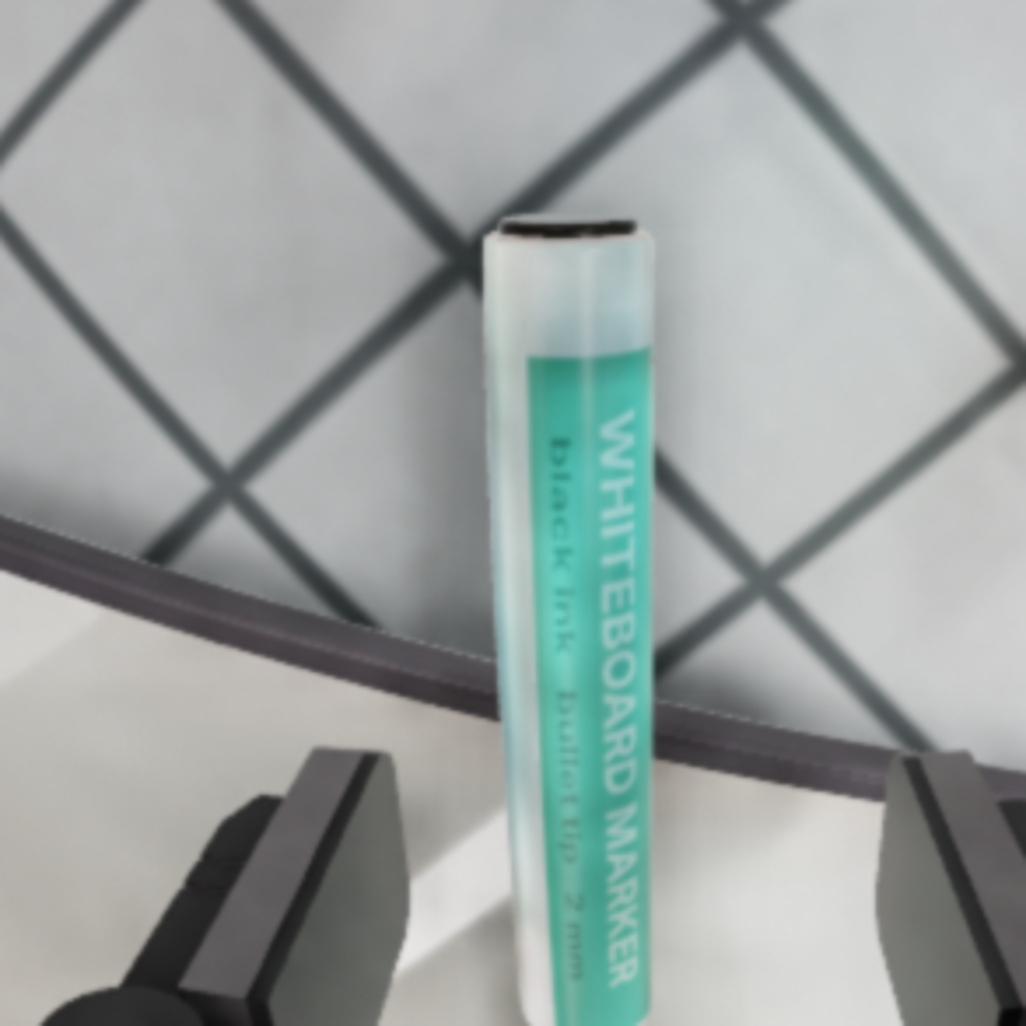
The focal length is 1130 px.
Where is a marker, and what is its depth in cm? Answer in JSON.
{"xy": [583, 372], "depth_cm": 9.4}
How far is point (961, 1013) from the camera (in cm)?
7.1
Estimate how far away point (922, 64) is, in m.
0.109
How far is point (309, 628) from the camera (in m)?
0.117
